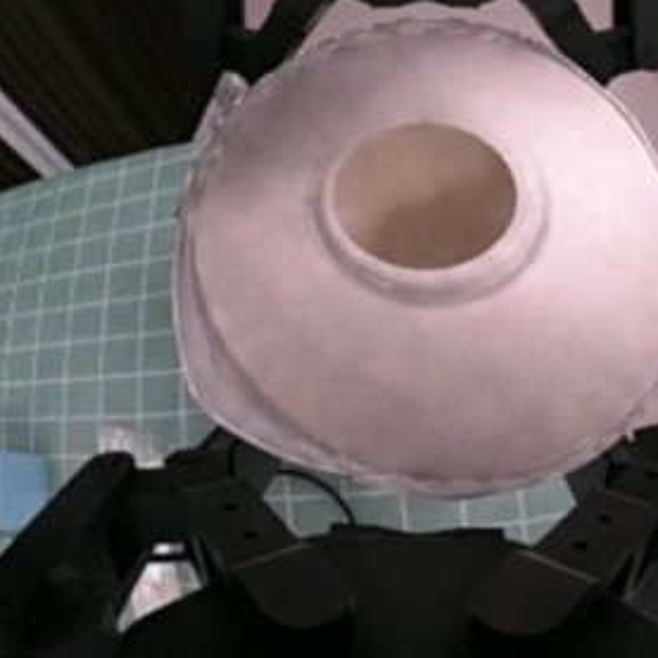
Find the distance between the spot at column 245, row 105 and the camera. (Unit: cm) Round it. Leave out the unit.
13
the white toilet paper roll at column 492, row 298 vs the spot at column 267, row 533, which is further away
white toilet paper roll at column 492, row 298
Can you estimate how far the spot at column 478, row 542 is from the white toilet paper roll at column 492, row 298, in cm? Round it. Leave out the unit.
5
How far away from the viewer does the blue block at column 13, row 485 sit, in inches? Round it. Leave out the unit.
16
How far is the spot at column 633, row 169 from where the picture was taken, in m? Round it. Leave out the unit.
0.10
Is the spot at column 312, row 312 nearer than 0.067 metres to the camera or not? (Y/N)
N.
